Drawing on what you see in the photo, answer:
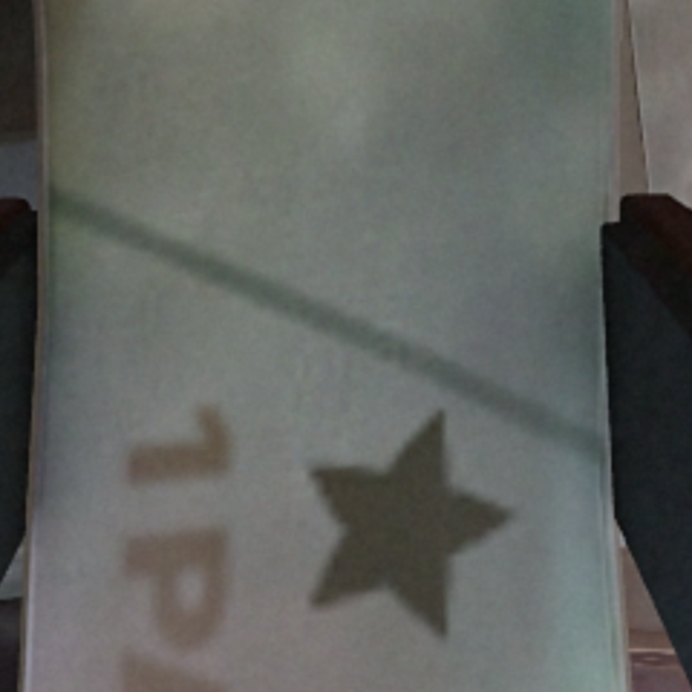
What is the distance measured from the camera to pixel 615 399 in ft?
0.31

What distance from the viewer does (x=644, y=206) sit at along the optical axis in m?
0.10

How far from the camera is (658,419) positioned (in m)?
0.08

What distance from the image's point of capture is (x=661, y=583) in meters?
0.08
